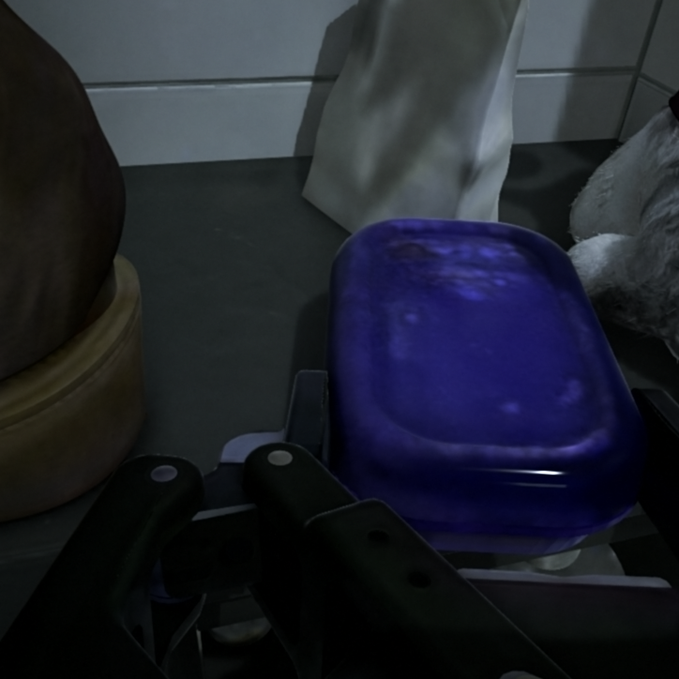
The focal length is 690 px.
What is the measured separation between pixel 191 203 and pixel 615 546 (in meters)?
0.29

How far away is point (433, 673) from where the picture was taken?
0.240 feet

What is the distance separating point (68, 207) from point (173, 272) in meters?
0.12

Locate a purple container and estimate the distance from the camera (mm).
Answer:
(458, 535), 143 mm

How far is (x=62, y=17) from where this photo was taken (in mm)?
277

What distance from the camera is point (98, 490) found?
0.563 ft

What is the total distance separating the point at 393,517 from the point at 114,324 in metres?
0.09

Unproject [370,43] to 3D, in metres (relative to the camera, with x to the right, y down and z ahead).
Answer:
(0.012, -0.110, 0.258)

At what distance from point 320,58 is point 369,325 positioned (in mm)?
192

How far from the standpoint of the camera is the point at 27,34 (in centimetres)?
12.7

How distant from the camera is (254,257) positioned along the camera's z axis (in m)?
0.26

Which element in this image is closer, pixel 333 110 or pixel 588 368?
pixel 588 368

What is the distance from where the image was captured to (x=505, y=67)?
0.21m

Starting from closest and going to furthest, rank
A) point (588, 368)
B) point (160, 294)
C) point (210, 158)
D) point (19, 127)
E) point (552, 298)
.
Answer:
1. point (19, 127)
2. point (588, 368)
3. point (552, 298)
4. point (160, 294)
5. point (210, 158)

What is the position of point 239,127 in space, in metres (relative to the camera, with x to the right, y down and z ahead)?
(-0.047, -0.100, 0.323)

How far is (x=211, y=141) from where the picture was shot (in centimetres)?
32.4

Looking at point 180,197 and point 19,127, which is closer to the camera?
point 19,127

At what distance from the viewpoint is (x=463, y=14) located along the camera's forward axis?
0.22 m
